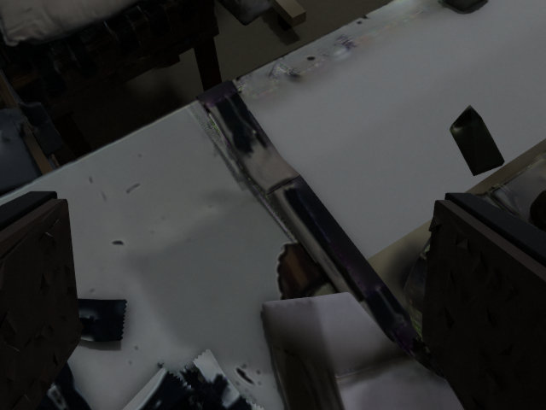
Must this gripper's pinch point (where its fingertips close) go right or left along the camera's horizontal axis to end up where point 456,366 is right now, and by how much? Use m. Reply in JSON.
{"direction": "right", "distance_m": 0.029}

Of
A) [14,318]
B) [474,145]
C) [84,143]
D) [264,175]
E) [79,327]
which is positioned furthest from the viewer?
[84,143]

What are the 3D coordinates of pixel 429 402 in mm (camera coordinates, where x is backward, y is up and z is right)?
(-310, -122, 96)

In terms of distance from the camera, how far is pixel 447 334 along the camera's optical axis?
0.243ft

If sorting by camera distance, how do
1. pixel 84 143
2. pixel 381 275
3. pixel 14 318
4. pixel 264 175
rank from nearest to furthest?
pixel 14 318 < pixel 381 275 < pixel 264 175 < pixel 84 143

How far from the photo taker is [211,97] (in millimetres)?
502

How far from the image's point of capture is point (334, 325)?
0.337 metres

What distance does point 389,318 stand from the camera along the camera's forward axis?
1.299ft

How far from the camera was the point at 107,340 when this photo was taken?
390 mm

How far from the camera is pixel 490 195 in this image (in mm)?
201

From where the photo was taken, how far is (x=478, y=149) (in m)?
0.261

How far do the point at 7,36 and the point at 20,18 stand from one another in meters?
0.036

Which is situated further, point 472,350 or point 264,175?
point 264,175

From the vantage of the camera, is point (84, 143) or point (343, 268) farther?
point (84, 143)

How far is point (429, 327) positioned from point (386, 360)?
26.0 centimetres

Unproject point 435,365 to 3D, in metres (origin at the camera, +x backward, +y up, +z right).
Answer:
(-0.375, -0.119, 0.121)

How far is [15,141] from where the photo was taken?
750 millimetres

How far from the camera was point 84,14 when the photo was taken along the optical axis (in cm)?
82.6

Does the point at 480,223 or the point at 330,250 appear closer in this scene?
the point at 480,223

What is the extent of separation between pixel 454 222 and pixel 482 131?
0.210 meters

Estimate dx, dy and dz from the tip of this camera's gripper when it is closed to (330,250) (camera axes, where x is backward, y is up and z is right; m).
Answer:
(-0.341, -0.028, 0.052)

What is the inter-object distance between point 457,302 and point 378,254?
360 mm

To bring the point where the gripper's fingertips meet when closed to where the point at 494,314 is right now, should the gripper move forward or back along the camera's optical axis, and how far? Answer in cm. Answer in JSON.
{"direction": "back", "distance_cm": 2.3}

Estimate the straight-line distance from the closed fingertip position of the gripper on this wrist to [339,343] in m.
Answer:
0.266

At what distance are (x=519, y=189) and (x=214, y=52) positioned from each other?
1.014 meters

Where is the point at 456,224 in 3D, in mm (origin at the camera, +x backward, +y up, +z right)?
(-71, -3, 26)
